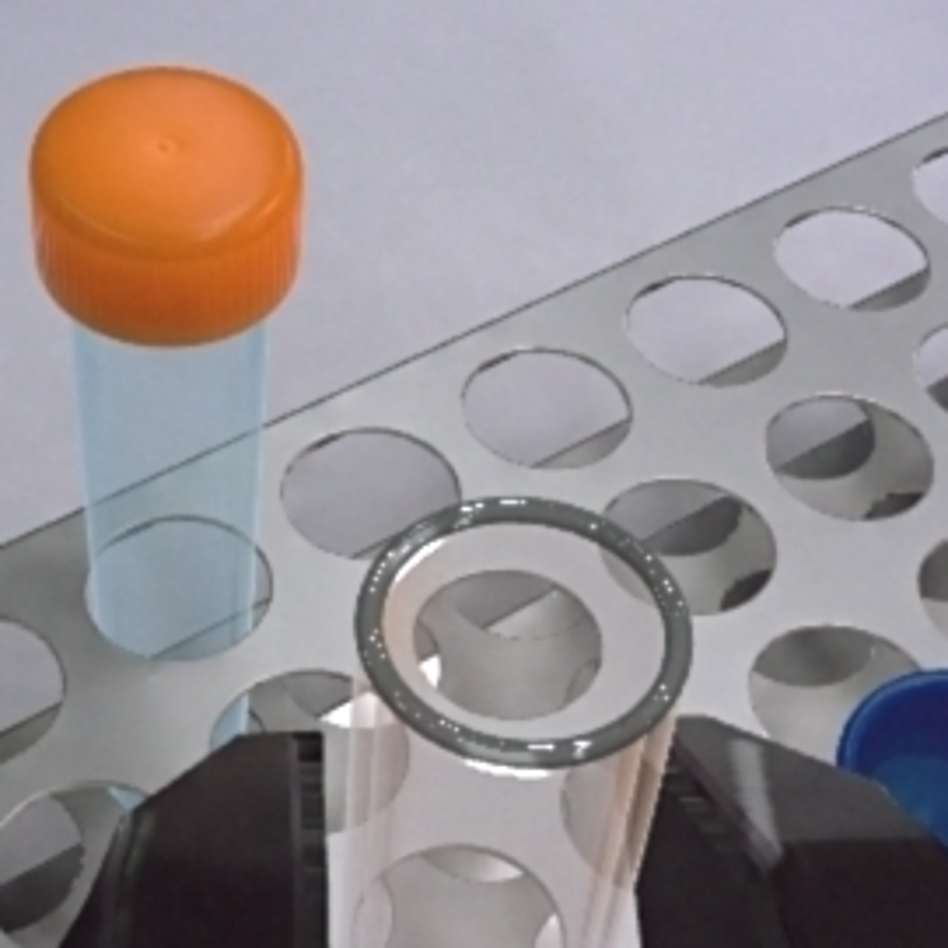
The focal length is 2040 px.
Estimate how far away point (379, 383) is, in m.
0.223
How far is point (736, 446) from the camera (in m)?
0.220
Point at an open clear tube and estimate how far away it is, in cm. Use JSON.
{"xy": [589, 645], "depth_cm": 10.0}
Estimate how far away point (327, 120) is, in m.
0.373
